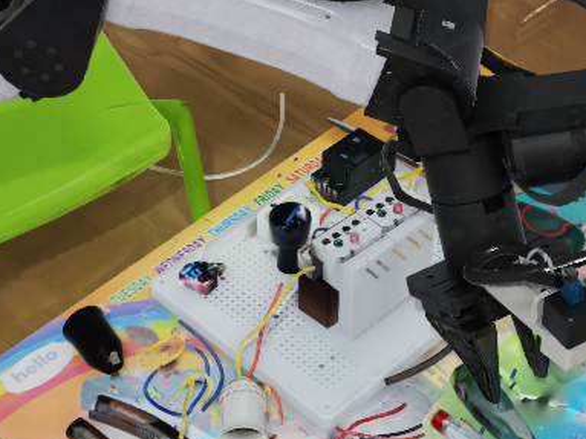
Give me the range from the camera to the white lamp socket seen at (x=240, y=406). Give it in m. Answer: 1.31 meters.
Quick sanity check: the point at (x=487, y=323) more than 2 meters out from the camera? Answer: No.
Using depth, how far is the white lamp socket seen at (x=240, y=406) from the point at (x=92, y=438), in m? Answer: 0.11 meters.
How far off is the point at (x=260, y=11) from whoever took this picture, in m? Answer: 1.16 meters.
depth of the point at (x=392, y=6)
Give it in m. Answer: 1.18 meters.
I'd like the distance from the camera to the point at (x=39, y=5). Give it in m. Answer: 1.16 meters.
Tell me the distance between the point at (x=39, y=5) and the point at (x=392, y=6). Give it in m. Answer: 0.22 meters.
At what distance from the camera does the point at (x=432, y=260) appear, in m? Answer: 1.39 meters.
